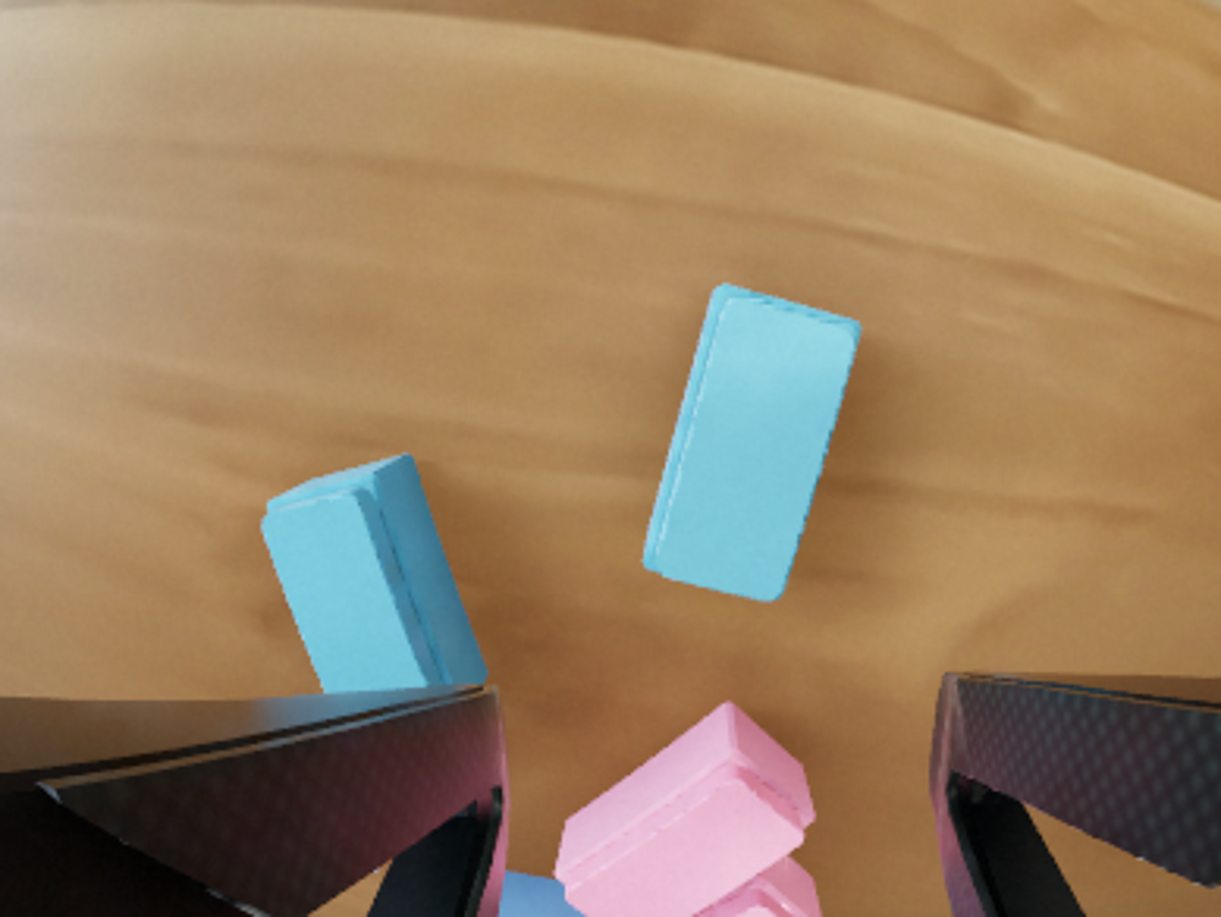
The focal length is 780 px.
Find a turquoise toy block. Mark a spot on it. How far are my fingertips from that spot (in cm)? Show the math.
Where the fingertips would meet: pixel (728, 762), depth ~ 7.1 cm
Turquoise toy block: pixel (717, 472), depth ~ 9.8 cm
Ahead = object depth - fingertip depth = 9.8 - 7.1 = 2.7 cm
Right of the fingertips ~ 0.0 cm
Down from the fingertips ~ -2.6 cm
Distance = sqrt(ahead**2 + right**2 + down**2) = sqrt(2.7**2 + 0.0**2 + (-2.6)**2) = 3.7 cm
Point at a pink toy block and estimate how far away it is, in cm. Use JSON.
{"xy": [626, 849], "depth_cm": 10.4}
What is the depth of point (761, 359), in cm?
9.7
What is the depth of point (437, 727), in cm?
4.7
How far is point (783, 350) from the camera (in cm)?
9.7
